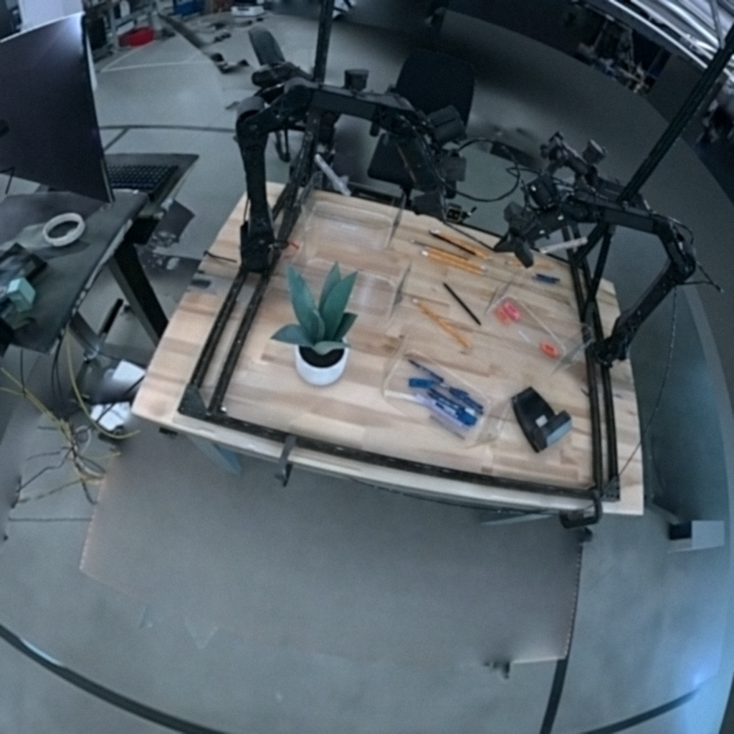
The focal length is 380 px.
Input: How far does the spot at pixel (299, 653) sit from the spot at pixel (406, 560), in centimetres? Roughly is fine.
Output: 59 cm
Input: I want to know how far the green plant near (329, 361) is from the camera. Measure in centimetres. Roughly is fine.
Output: 70 cm
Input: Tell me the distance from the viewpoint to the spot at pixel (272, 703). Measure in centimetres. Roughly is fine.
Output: 103 cm
